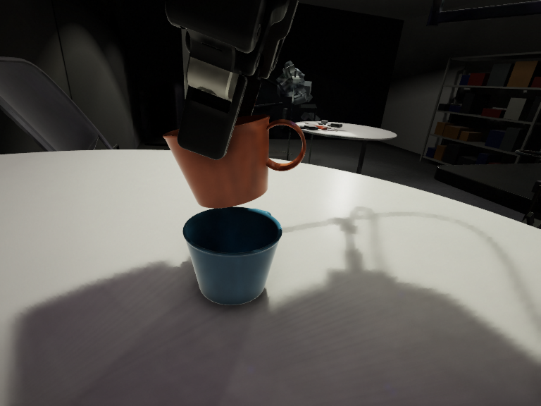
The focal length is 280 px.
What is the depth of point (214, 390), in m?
0.12
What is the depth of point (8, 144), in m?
1.30
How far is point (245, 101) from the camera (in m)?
0.17
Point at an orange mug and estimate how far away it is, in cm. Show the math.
Pixel: (220, 186)
Edge pixels: (181, 172), (305, 147)
Size in the image = √((305 − 181)² + (172 − 147)²) = 126 px
True size ≈ 6.9 cm
Distance from the camera = focal length × true size ÷ size in the image = 280 × 6.9 ÷ 126 = 15.3 cm
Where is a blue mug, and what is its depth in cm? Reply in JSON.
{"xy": [237, 234], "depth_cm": 19.6}
